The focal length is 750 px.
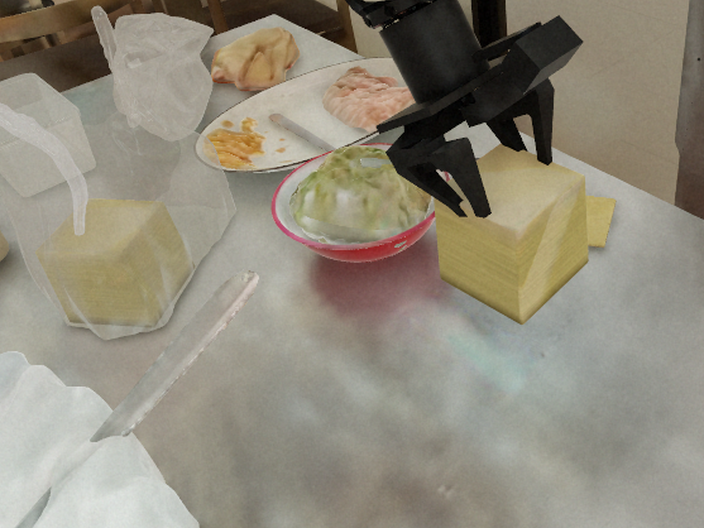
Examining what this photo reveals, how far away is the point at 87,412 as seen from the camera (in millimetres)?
416

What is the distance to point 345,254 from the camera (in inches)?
27.73

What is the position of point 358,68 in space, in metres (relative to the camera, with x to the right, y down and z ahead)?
(0.013, -0.267, 1.024)

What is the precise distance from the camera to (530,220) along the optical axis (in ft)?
1.588

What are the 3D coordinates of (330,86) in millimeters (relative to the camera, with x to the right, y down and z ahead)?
(-23, -236, 1004)

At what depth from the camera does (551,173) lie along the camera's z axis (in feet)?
1.695

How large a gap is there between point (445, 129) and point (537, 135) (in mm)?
67

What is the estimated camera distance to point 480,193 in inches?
19.09

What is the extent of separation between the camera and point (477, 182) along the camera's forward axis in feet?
1.574

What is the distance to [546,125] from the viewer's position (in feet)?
1.679

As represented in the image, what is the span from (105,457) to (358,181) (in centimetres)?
38.6

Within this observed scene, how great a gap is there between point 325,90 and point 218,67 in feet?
0.636

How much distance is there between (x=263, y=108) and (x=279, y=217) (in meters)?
0.297

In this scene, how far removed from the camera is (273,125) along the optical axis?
3.200 ft

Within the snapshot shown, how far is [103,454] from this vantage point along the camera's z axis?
15.07 inches

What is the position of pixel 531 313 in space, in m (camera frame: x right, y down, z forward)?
(0.132, 0.036, 0.532)
